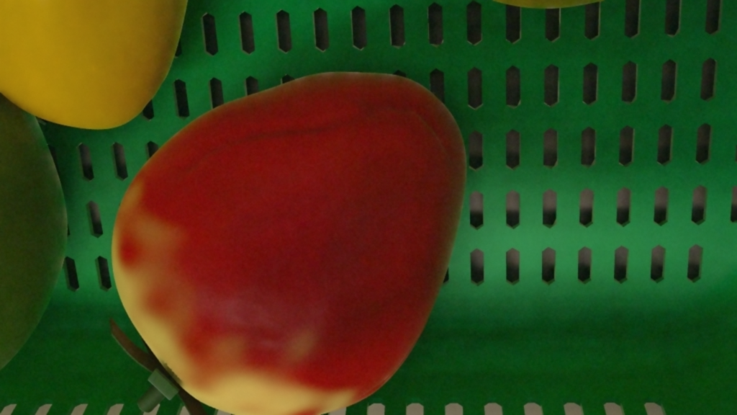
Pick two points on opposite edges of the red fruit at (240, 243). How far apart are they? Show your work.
Real size ~ 5.2 cm
Opposite edges: (112, 243), (454, 243)
Size in pixels = 454 - 112 = 342 px
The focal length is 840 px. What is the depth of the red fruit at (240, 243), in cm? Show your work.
Depth = focal length * real size / size in pixels = 840 * 5.2 / 342 = 12.8 cm
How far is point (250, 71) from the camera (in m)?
0.158
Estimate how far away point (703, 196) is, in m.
0.164
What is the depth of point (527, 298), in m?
0.168
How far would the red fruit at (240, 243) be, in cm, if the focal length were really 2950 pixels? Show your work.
Depth = focal length * real size / size in pixels = 2950 * 5.2 / 342 = 44.9 cm
